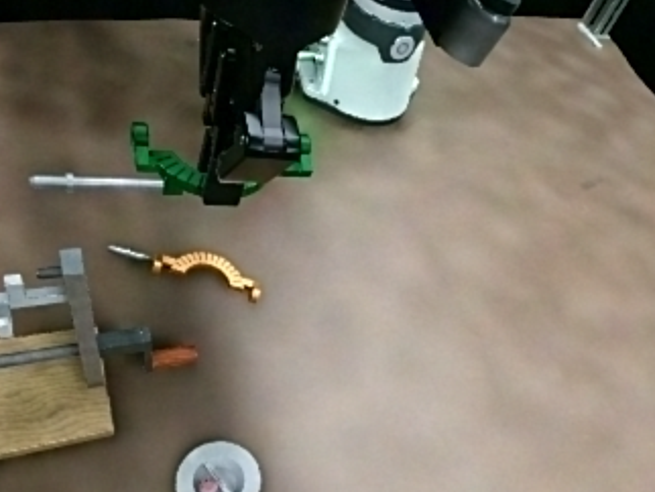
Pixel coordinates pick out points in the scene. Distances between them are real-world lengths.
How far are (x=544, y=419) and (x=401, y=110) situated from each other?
490 mm

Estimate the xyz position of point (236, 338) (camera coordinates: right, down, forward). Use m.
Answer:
(-0.093, 0.102, 0.657)

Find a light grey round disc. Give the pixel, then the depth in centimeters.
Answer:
[218, 460], 56.2 centimeters

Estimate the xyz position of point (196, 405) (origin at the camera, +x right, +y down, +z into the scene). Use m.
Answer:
(-0.125, 0.158, 0.601)

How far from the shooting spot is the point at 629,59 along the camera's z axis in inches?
48.76

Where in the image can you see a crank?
(66,350)

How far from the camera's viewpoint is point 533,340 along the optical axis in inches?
29.07

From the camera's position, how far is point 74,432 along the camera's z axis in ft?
1.79

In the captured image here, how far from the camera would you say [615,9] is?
1231mm

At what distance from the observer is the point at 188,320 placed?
2.166 feet

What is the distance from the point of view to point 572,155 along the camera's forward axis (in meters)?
1.00

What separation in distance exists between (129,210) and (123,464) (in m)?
0.30

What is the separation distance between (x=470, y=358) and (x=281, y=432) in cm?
24.2

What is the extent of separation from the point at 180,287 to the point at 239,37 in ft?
1.37

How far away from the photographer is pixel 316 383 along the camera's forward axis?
64.2 cm

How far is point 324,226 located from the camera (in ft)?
2.58
